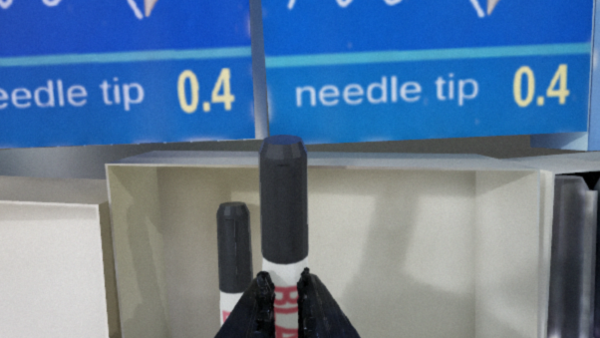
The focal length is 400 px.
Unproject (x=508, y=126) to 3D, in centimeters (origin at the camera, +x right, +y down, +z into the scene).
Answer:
(5.0, -1.0, 9.7)

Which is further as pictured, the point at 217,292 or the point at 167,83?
the point at 217,292

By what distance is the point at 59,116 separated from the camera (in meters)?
0.095

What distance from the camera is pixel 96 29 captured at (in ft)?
0.305

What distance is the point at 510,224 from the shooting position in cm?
10.4

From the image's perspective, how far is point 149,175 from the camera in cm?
11.7

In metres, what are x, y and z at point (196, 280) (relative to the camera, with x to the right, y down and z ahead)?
(-0.033, 0.035, 0.127)

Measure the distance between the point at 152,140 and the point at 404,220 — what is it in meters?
0.077

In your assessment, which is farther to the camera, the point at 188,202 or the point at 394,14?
the point at 188,202

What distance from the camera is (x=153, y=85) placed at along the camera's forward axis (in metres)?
0.094

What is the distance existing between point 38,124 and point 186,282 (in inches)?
2.45

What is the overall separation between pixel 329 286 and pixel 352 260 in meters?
0.011

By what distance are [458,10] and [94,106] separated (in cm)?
8.8

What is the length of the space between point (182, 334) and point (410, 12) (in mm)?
115

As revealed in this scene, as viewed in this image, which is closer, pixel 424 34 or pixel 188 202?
pixel 424 34

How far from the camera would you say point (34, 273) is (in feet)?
0.415

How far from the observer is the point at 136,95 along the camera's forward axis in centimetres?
9.5

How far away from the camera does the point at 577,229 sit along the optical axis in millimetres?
102

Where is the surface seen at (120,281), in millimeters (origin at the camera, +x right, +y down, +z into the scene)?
(-43, 27, 95)

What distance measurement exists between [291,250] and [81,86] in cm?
6.3

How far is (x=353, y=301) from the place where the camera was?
12.8 centimetres
